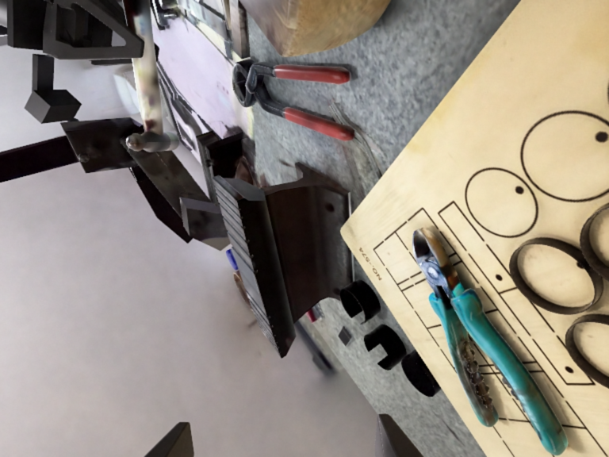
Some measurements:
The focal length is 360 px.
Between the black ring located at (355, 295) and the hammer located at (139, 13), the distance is 35.1 centimeters.
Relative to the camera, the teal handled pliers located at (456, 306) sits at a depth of 24.6 centimeters.
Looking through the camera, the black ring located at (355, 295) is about 40.4 centimeters away.
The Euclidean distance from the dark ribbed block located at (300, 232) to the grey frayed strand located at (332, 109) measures 14.4 centimeters.
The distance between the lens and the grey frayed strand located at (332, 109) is 31.8 centimeters.
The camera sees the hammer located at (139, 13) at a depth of 32.3 centimeters.
